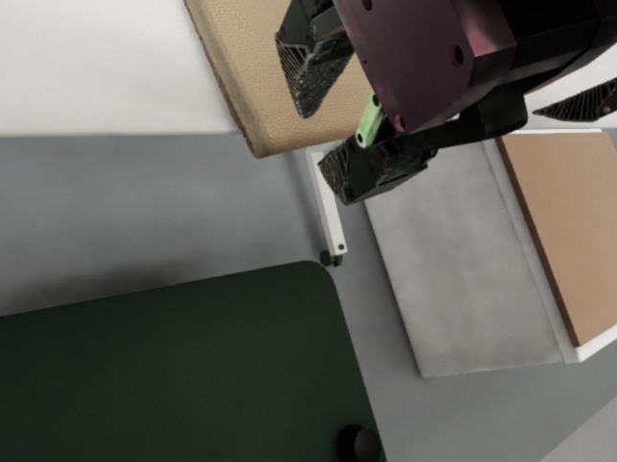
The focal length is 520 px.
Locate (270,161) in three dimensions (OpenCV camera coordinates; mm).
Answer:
(-98, -180, 1347)

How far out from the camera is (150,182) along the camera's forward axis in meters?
1.13

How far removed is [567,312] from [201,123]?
1.01 metres

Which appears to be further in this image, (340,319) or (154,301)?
(340,319)

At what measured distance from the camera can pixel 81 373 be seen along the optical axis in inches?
25.22

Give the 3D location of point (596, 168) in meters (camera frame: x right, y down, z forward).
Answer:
(0.757, -0.164, 1.380)

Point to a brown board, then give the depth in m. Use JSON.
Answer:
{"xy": [592, 273], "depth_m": 1.188}

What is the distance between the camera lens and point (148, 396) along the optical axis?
681mm

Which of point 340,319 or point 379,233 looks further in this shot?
point 379,233

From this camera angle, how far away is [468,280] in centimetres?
126.9

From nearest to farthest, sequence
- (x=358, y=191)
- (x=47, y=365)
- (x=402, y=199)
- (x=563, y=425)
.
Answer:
(x=358, y=191), (x=47, y=365), (x=402, y=199), (x=563, y=425)

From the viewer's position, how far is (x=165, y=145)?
117.9 centimetres

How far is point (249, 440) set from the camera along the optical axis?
74.5 cm

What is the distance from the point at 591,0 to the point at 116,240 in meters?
1.02

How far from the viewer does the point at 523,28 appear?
4.96 inches

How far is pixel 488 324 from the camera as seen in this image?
4.076 feet

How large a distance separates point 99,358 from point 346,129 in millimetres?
485

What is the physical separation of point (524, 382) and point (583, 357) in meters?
0.66
